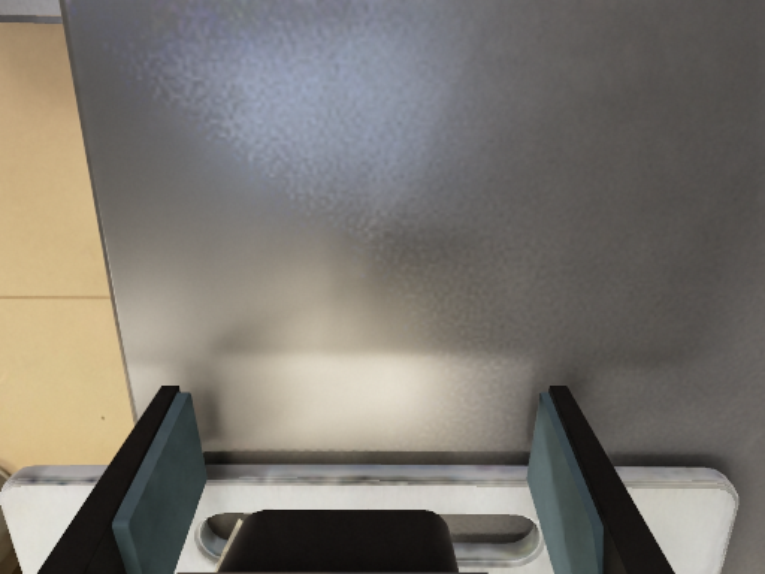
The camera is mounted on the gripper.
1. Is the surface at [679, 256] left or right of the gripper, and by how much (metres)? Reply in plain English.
The arm's lateral step to align the jaws with the surface at [679, 256] is 0.075 m right.
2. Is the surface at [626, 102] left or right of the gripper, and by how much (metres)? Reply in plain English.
The arm's lateral step to align the jaws with the surface at [626, 102] is 0.057 m right.
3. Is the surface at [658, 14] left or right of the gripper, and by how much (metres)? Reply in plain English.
The arm's lateral step to align the jaws with the surface at [658, 14] is 0.061 m right.
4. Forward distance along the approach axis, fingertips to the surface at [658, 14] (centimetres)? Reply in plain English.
The surface at [658, 14] lies ahead of the gripper tips, along the gripper axis, by 2.2 cm.
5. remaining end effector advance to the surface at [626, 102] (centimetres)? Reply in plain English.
Projected onto the approach axis, the distance from the fingertips to the surface at [626, 102] comes to 2.0 cm.
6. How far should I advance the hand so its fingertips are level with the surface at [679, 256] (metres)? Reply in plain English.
The forward offset of the surface at [679, 256] from the gripper's fingertips along the gripper's pointing direction is 0.016 m.
